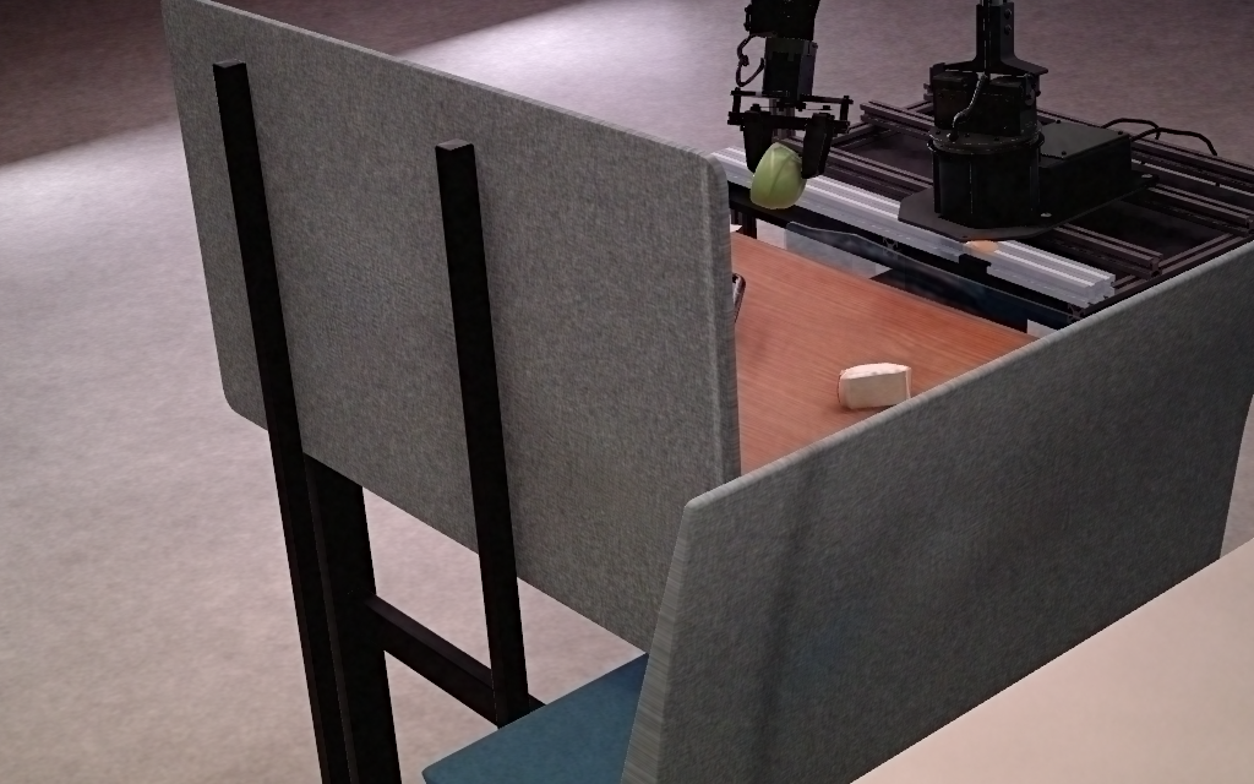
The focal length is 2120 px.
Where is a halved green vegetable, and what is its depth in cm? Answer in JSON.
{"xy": [775, 173], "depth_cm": 163.7}
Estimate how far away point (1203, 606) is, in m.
1.214
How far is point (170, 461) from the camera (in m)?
3.071
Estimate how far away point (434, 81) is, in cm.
149.2
